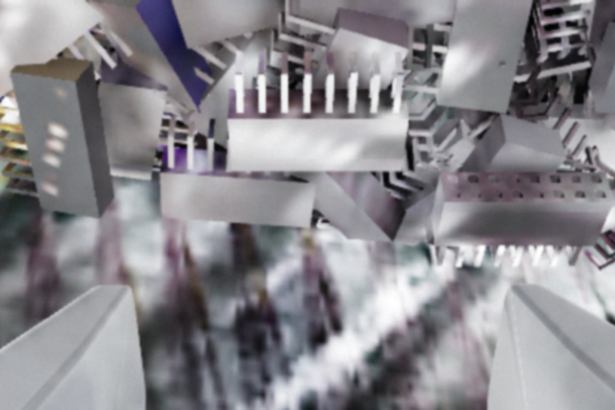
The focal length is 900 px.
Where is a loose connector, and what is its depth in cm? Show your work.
Pixel: (262, 125)
Endpoints: (228, 111), (408, 111)
Size in the image = 408 - 228 = 180 px
True size ≈ 2.1 cm
Distance from the camera = focal length · true size / size in the image = 900 · 2.1 / 180 = 10.5 cm
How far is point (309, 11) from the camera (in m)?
0.100
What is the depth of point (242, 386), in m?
0.118
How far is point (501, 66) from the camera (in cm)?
10.7
